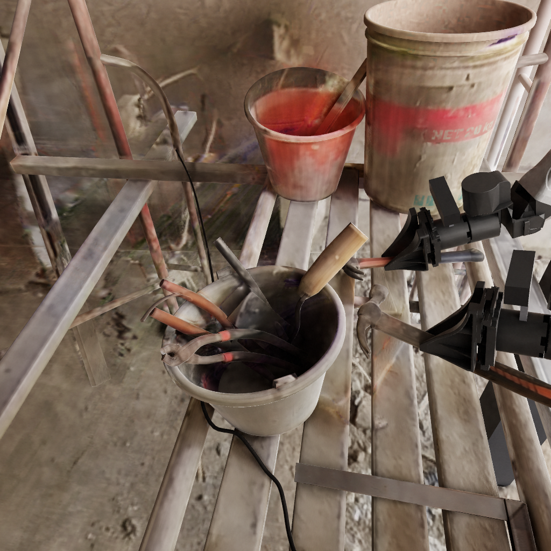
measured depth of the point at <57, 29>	1.70 metres
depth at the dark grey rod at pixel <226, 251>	0.65 metres
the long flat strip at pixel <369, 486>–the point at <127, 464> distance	1.25 metres
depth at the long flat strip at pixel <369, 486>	0.58 metres
